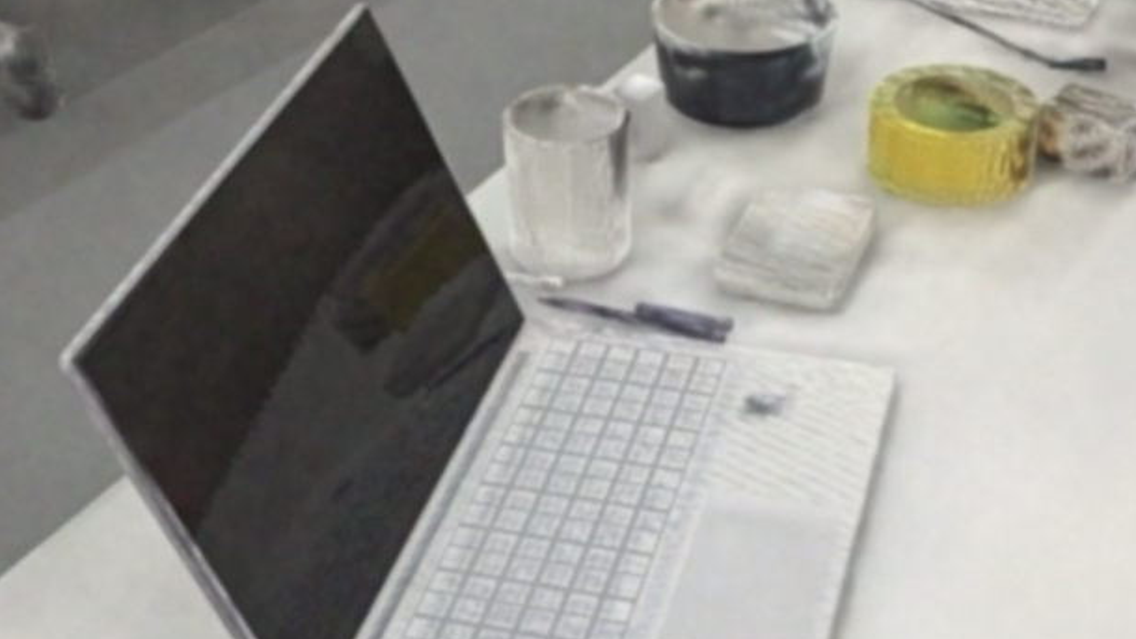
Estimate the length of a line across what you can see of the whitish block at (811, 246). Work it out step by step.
True size ≈ 8.5 cm
Opposite edges: (734, 231), (860, 257)
Apparent size = √((860 − 734)² + (257 − 231)²) = 129 px
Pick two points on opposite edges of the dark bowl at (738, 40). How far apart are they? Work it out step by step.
True size ≈ 13.0 cm
Opposite edges: (655, 50), (832, 50)
Apparent size = 832 − 655 = 177 px
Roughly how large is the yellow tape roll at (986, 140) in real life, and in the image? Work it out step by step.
True size ≈ 11.7 cm
Opposite edges: (867, 128), (1035, 143)
Apparent size = √((1035 − 867)² + (143 − 128)²) = 169 px
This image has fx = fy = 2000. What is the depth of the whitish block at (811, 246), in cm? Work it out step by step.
Depth = focal length × true size ÷ apparent size = 2000 × 8.5 ÷ 129 = 131.8 cm
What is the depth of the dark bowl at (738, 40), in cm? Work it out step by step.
Depth = focal length × true size ÷ apparent size = 2000 × 13.0 ÷ 177 = 146.9 cm
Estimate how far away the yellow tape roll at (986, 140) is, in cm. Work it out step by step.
Depth = focal length × true size ÷ apparent size = 2000 × 11.7 ÷ 169 = 138.5 cm
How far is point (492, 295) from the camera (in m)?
1.22
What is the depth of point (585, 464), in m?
1.13
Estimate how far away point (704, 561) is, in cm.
106.3
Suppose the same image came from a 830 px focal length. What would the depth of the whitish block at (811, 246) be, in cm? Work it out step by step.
Depth = focal length × true size ÷ apparent size = 830 × 8.5 ÷ 129 = 54.7 cm
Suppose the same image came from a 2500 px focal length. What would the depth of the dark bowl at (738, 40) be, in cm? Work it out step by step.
Depth = focal length × true size ÷ apparent size = 2500 × 13.0 ÷ 177 = 183.6 cm
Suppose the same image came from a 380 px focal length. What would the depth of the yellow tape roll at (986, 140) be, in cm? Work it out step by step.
Depth = focal length × true size ÷ apparent size = 380 × 11.7 ÷ 169 = 26.3 cm
